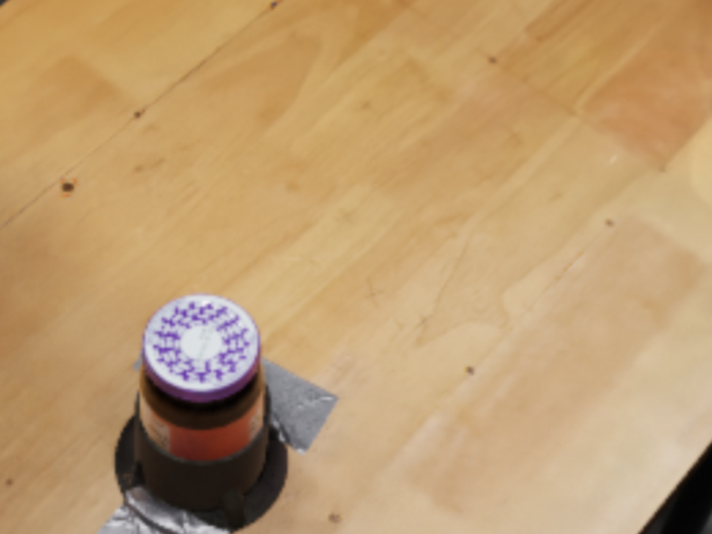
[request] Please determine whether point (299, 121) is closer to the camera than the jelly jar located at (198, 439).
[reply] no
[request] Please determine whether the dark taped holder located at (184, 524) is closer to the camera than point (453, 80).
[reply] yes
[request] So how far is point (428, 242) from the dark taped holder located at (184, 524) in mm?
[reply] 267mm
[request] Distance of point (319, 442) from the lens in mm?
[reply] 1134mm
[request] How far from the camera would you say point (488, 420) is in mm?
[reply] 1151mm
